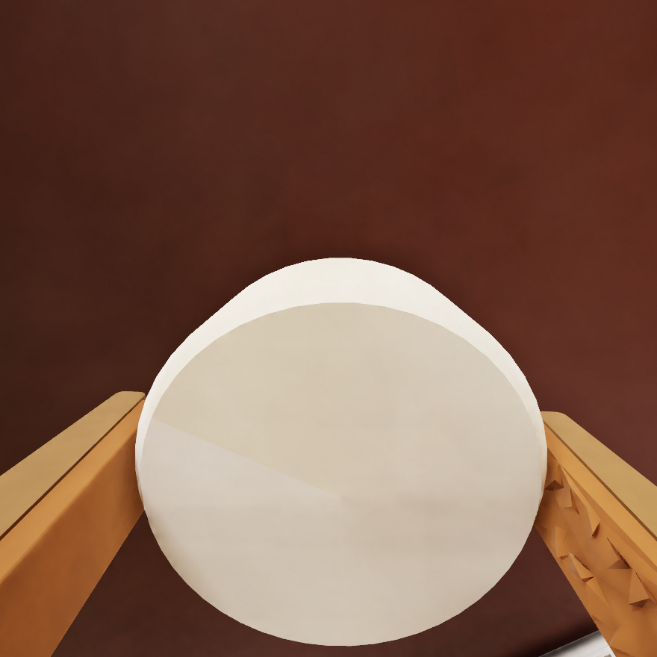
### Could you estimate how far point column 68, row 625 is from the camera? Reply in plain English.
Point column 68, row 625 sits about 0.041 meters away.

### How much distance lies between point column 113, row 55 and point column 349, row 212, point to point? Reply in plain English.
roughly 0.058 meters

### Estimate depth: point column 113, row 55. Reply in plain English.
0.092 meters or so.

